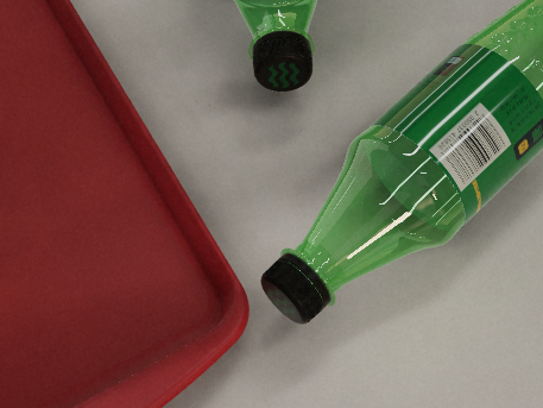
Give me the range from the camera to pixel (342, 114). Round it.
roughly 67 cm

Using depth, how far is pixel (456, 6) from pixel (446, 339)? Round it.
roughly 20 cm

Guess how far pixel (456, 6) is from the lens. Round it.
roughly 70 cm

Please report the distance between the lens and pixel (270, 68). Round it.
roughly 65 cm

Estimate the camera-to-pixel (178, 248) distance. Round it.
roughly 63 cm

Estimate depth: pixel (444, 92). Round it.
roughly 59 cm

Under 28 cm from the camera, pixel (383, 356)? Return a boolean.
false

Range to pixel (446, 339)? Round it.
roughly 59 cm

